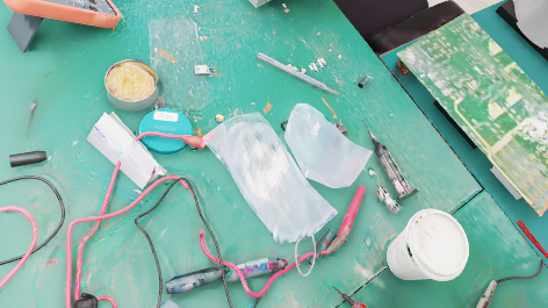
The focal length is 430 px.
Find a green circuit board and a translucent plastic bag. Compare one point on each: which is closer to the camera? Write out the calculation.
Green circuit board: at (526, 145), depth ≈ 70.1 cm
Translucent plastic bag: at (329, 169), depth ≈ 58.8 cm
Compare the depths: 58.8 < 70.1
Closer to the camera: translucent plastic bag
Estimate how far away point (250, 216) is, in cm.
54.4
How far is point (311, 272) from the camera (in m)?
0.532
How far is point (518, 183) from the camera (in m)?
0.657
